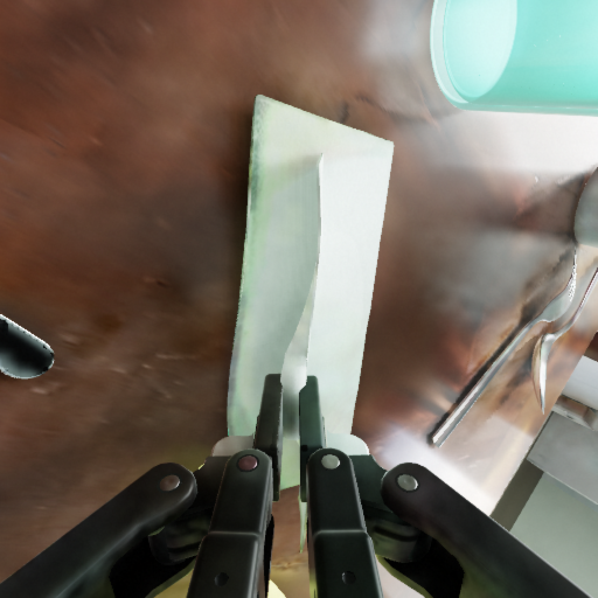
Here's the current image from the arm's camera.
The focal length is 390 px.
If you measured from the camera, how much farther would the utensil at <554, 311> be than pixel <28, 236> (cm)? 19.9 cm
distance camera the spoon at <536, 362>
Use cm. 31.6 cm
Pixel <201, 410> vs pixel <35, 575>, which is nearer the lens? pixel <35, 575>
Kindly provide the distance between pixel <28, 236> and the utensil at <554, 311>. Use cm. 33.6 cm
